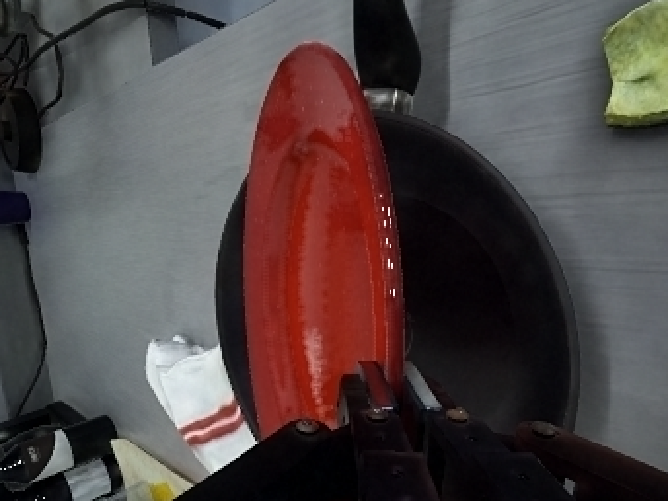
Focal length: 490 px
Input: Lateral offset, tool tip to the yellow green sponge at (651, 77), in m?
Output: 0.139 m right
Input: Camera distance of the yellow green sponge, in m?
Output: about 0.231 m
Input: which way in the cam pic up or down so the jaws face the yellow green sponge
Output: up
